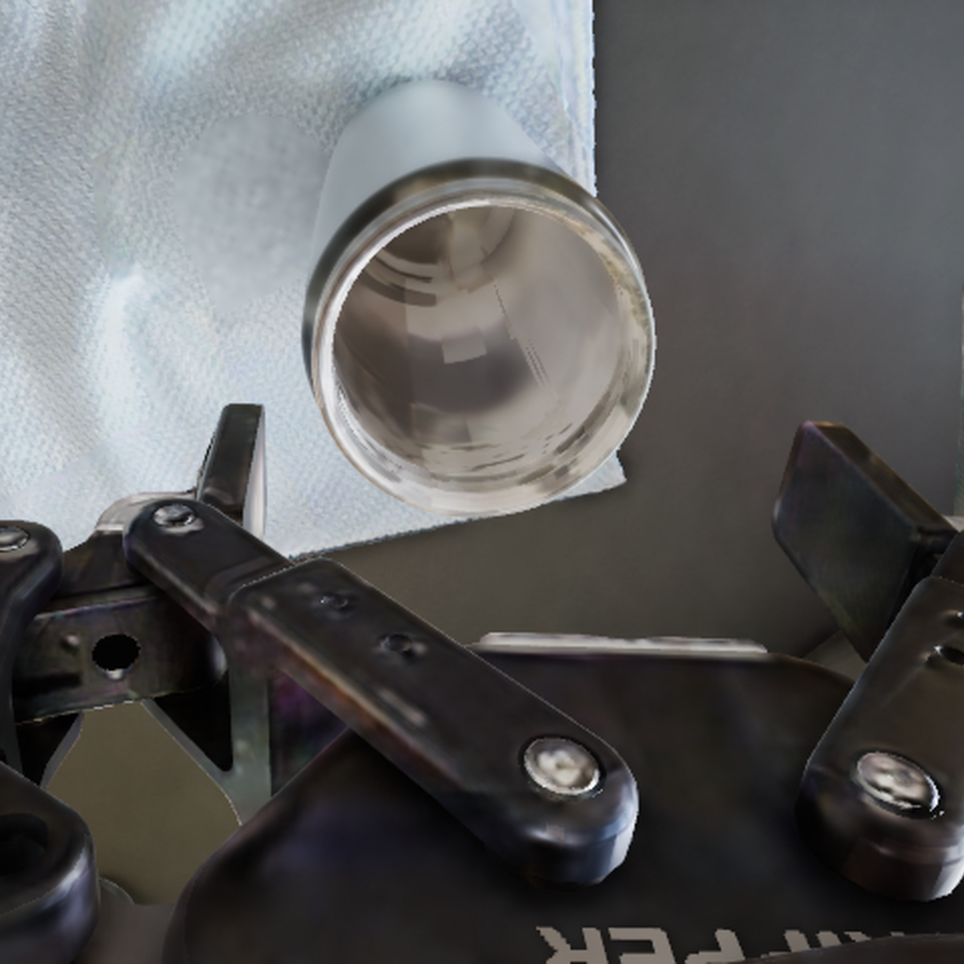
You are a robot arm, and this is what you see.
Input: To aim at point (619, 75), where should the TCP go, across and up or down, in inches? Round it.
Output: Relative to where the gripper currently aims, point (619, 75) lies 3 in right and 1 in up.
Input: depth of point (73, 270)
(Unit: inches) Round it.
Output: Point (73, 270) is at a depth of 16 in.
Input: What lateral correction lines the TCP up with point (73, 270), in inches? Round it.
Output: The sideways correction needed to align the end effector with point (73, 270) is 6 in left.
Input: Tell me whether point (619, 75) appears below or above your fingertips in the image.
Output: In the image, point (619, 75) is above the fingertips.
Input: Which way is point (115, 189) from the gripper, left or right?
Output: Aligning the TCP with point (115, 189) requires a shift to the left.
